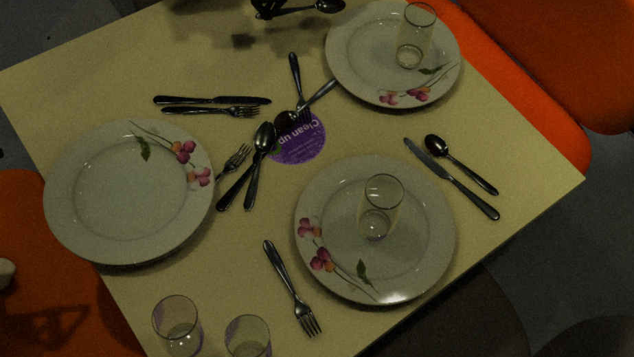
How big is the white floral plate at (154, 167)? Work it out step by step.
True span: about 27.2 cm
Edge pixels: (46, 219), (211, 163)
Span in pixels = sqrt((211 - 46)^2 + (219 - 163)^2) = 174 px
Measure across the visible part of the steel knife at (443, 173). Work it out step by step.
True span: about 22.3 cm
Edge pixels: (403, 140), (498, 219)
Span in pixels = sqrt((498 - 403)^2 + (219 - 140)^2) = 124 px
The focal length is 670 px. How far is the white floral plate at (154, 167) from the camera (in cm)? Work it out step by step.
Distance from the camera = focal length * true span / span in pixels = 670 * 27.2 / 174 = 104.7 cm
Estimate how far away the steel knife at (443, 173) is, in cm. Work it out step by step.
Distance from the camera = focal length * true span / span in pixels = 670 * 22.3 / 124 = 120.5 cm
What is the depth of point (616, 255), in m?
2.026
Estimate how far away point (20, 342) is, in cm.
125.5
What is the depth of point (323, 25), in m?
1.392
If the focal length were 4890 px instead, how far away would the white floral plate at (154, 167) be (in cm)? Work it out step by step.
Distance from the camera = focal length * true span / span in pixels = 4890 * 27.2 / 174 = 764.4 cm
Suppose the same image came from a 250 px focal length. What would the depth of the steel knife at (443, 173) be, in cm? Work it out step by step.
Distance from the camera = focal length * true span / span in pixels = 250 * 22.3 / 124 = 45.0 cm
